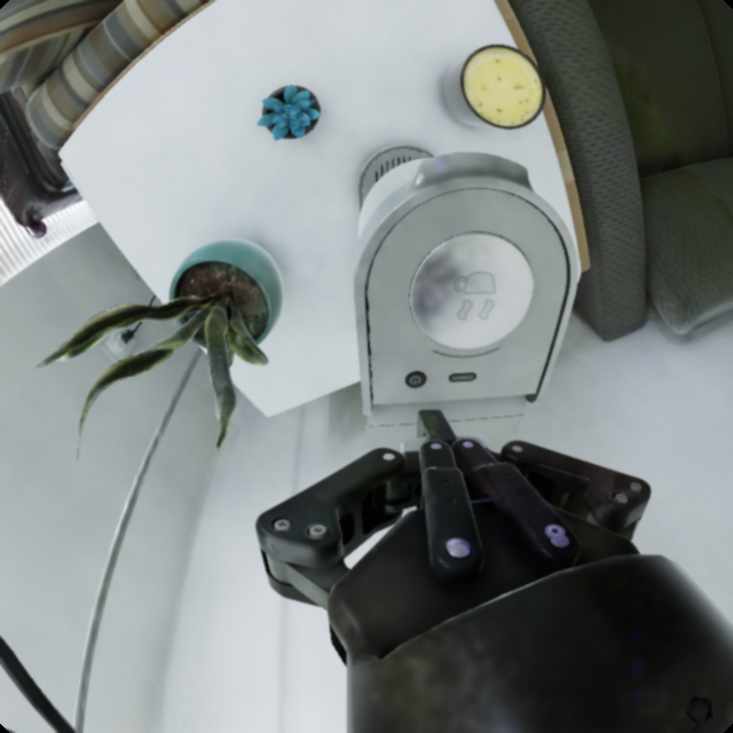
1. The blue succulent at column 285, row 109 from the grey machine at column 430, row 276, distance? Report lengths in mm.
Approximately 267 mm.
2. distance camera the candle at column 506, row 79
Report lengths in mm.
Approximately 238 mm.
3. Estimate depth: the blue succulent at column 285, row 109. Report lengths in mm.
Approximately 274 mm.
